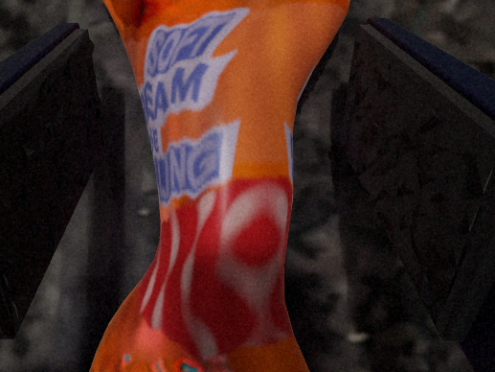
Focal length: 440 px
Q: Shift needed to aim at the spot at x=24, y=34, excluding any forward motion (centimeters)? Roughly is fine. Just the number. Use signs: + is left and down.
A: (+5, +0)
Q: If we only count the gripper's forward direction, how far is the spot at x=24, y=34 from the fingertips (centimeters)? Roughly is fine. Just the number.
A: 3
